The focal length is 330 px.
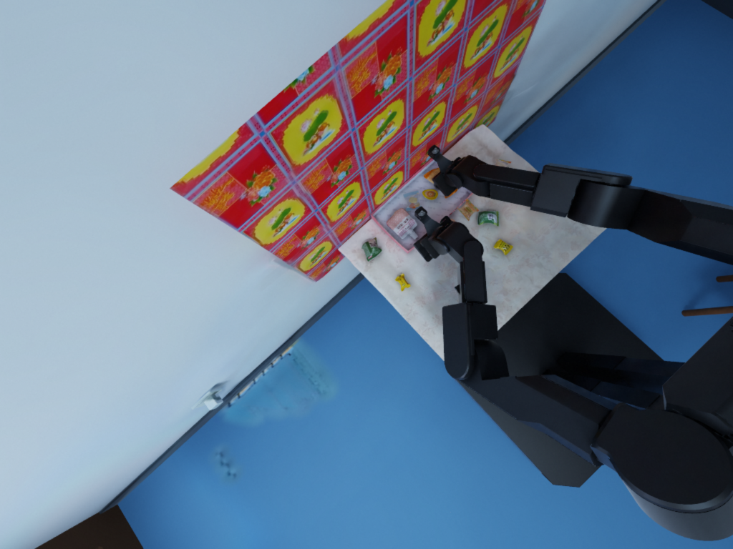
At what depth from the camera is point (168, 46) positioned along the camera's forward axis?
0.323 meters

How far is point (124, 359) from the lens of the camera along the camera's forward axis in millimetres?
687

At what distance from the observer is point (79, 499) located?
1.159m

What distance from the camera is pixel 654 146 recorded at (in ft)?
5.251

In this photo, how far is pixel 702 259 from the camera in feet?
4.850

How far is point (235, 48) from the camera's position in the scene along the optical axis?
0.369 metres

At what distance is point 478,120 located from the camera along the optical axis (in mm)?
1104

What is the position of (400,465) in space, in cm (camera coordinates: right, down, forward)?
(15.0, 84.5, 145.7)

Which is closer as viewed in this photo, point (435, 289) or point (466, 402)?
point (435, 289)

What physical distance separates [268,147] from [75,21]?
0.854 feet

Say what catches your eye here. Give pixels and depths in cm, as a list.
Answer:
- pink white jelly pouch [403, 220]: 102.9 cm

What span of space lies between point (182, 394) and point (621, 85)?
2413 mm

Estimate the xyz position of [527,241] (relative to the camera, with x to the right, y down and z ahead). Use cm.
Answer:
(49.2, -10.1, 100.6)

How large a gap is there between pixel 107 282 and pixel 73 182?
192mm

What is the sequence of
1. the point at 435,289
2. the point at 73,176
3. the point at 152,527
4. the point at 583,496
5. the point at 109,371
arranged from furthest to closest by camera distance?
the point at 152,527 > the point at 583,496 > the point at 435,289 > the point at 109,371 > the point at 73,176

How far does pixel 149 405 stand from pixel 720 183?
2481mm

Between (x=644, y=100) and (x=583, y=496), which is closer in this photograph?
(x=583, y=496)

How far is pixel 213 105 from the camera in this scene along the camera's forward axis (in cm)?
40.2
